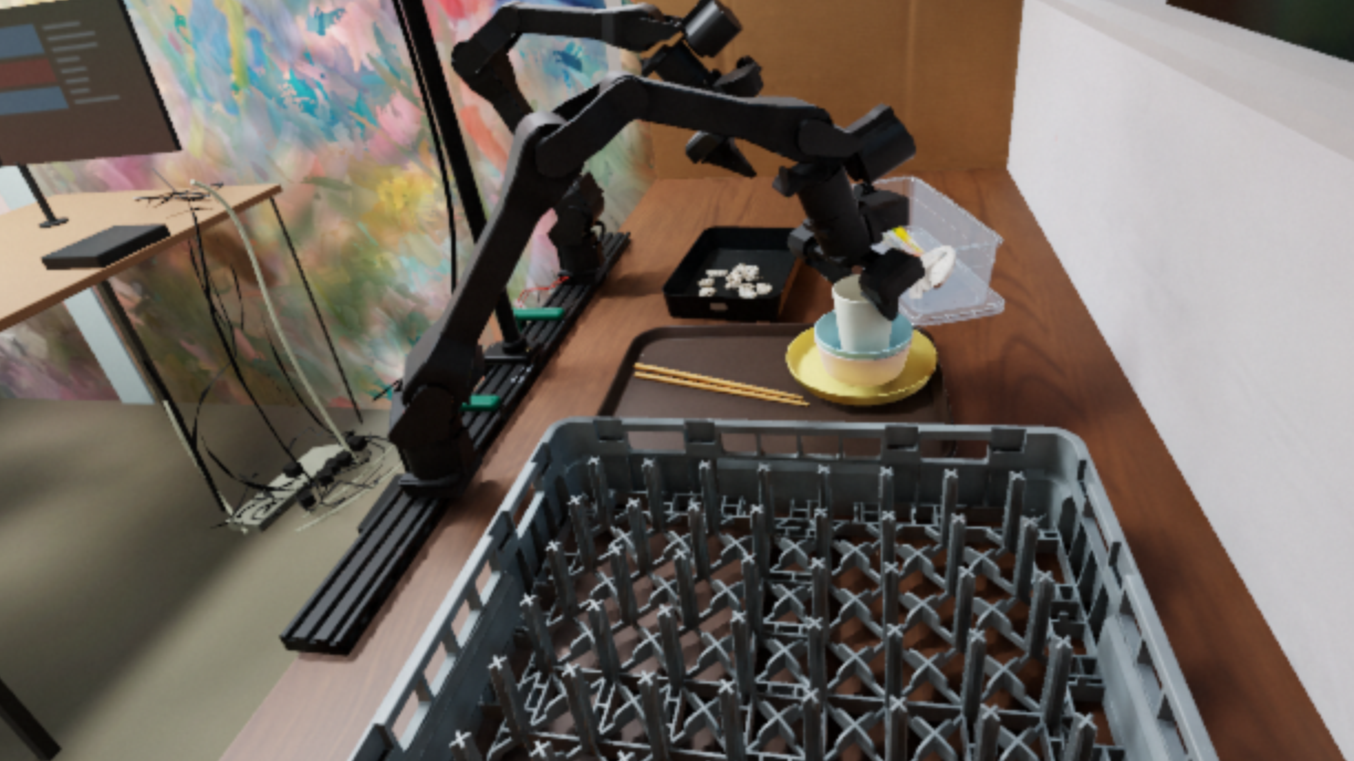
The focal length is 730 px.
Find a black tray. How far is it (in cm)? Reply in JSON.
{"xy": [735, 253], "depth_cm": 129.3}
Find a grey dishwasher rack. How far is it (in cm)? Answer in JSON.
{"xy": [1058, 485], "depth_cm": 64.7}
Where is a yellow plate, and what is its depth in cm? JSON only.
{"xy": [919, 355], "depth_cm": 93.5}
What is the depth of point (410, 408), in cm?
69.5
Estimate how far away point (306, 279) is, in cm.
216.4
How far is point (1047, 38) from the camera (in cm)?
122.7
